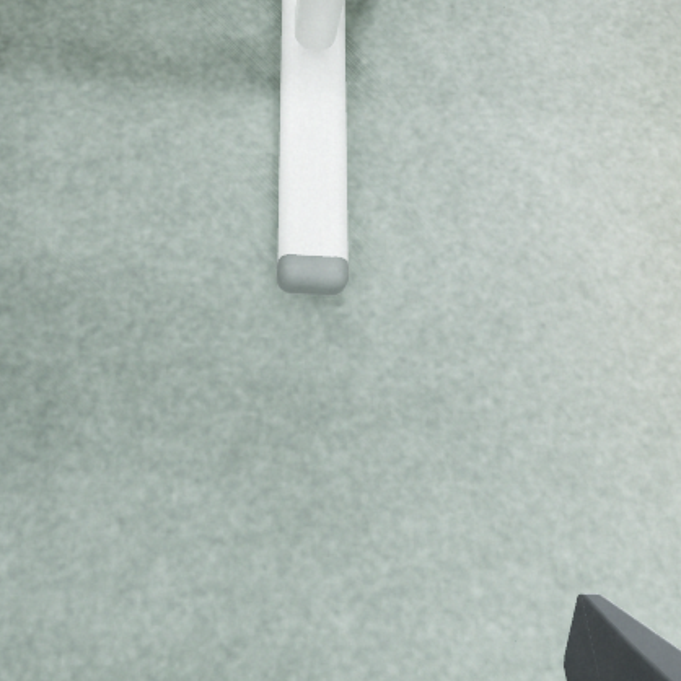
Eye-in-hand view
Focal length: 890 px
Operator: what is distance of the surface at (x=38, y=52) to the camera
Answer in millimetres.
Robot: 848mm
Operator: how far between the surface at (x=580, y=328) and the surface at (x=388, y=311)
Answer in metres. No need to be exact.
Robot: 0.18m
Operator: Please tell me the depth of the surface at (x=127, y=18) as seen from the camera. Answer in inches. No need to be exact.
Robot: 35in
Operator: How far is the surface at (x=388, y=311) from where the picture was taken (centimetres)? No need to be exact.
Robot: 80cm
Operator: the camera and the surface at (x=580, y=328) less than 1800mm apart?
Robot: Yes
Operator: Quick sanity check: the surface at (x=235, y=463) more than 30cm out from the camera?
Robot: Yes
